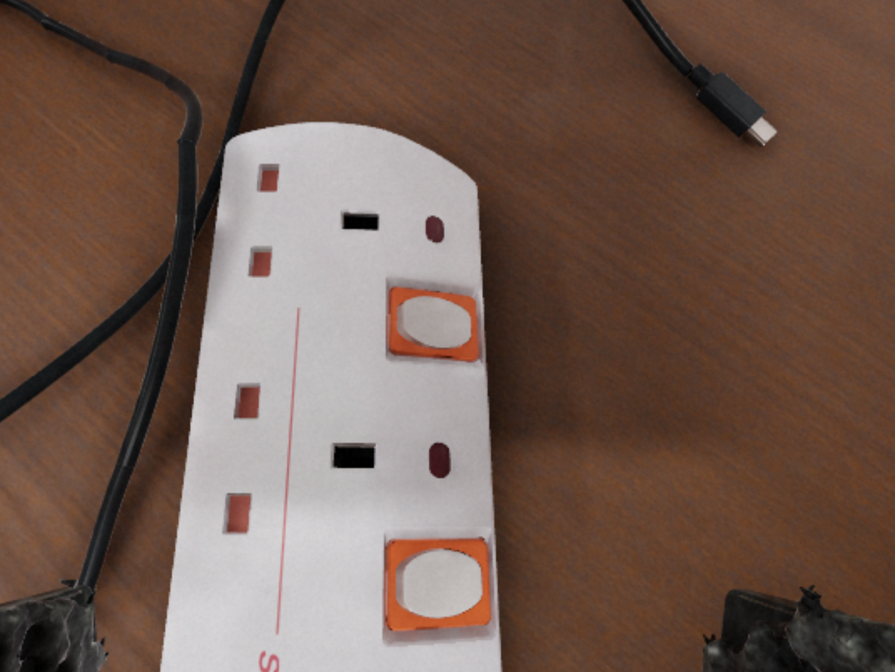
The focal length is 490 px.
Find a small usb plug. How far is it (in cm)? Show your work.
Position in the image: (722, 92)
Opposite edges: (692, 69), (769, 140)
Size in pixels = √((769 − 692)² + (140 − 69)²) = 105 px
Physical size ≈ 3.4 cm
Depth = focal length × physical size ÷ size in pixels = 490 × 3.4 ÷ 105 = 15.9 cm
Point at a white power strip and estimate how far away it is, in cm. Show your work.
Position in the image: (306, 442)
Opposite edges: (188, 444), (490, 444)
Size in pixels = 490 − 188 = 302 px
Physical size ≈ 6.3 cm
Depth = focal length × physical size ÷ size in pixels = 490 × 6.3 ÷ 302 = 10.2 cm
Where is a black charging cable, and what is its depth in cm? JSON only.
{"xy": [164, 338], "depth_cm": 10.1}
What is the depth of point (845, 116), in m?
0.165
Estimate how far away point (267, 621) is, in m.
0.089
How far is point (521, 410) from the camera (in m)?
0.131
